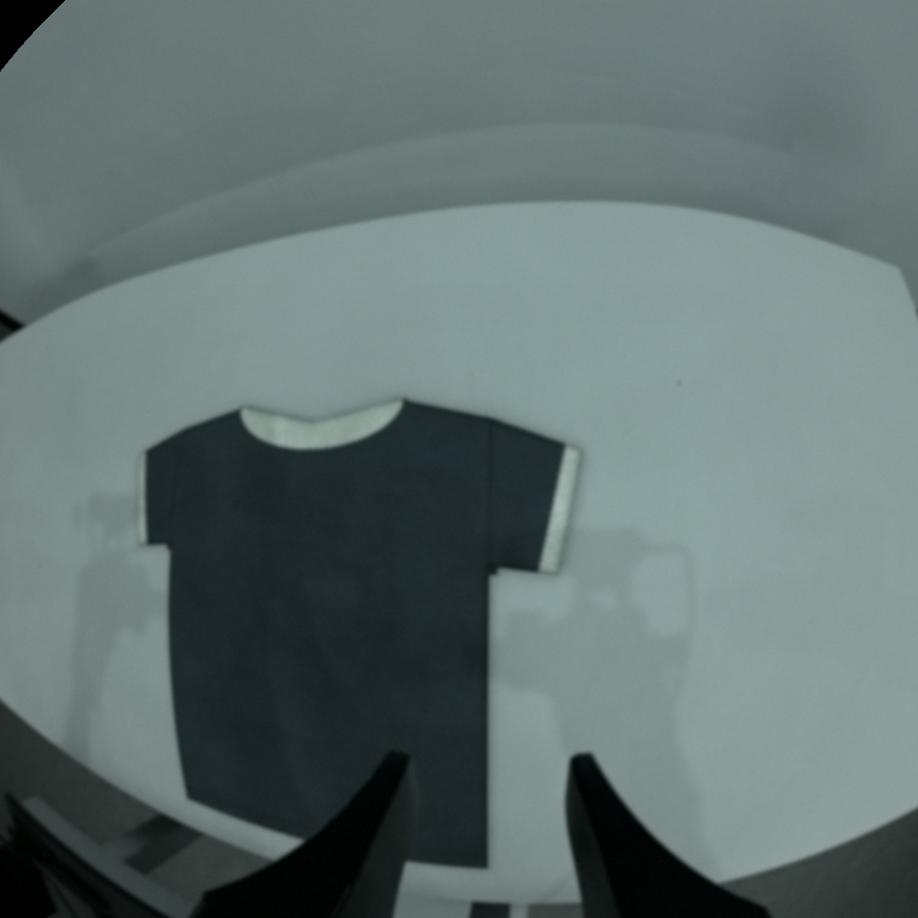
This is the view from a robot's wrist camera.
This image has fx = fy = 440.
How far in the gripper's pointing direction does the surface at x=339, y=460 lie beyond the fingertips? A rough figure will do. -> About 25 centimetres.
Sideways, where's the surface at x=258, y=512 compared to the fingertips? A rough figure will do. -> Left by 21 centimetres.
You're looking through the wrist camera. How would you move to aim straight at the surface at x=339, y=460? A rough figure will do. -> Left by 13 centimetres, up by 6 centimetres.
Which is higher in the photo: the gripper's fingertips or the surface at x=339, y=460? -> The surface at x=339, y=460.
